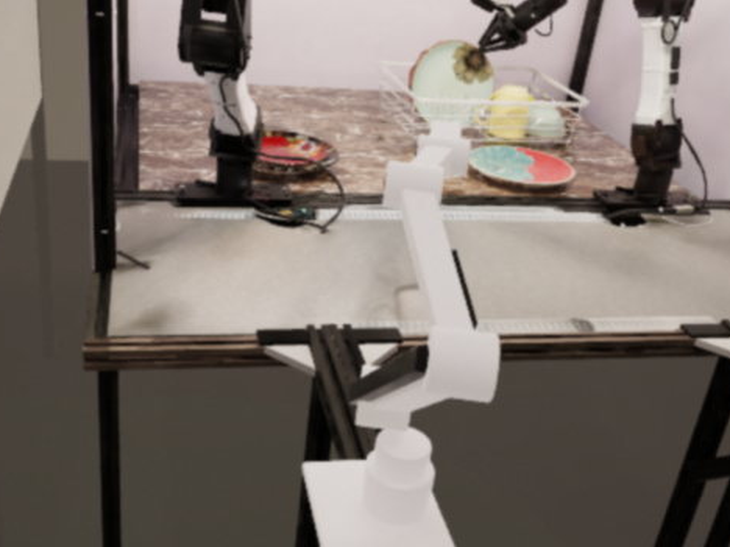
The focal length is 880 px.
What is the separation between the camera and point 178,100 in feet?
6.624

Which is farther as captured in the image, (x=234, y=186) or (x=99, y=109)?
(x=234, y=186)

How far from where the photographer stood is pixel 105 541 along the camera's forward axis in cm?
147.8

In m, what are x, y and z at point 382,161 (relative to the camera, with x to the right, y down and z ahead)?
(0.036, -0.229, 1.797)

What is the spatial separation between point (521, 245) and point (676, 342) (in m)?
0.322

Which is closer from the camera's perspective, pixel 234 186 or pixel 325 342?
pixel 325 342

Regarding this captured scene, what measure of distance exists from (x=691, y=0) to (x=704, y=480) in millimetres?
847

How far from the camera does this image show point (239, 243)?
1372mm

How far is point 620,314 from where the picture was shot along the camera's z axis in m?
1.306

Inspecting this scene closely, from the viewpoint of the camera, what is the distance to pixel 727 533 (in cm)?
183.1

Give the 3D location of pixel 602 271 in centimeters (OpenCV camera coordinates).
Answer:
(38.0, -0.3, 142.9)

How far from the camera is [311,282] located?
1.283 m

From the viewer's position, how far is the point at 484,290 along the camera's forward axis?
1.323 meters

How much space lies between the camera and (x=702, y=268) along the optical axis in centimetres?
148.3

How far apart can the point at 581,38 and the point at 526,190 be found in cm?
83.3

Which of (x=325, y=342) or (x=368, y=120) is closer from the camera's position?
(x=325, y=342)

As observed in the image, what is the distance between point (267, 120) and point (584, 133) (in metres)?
0.762
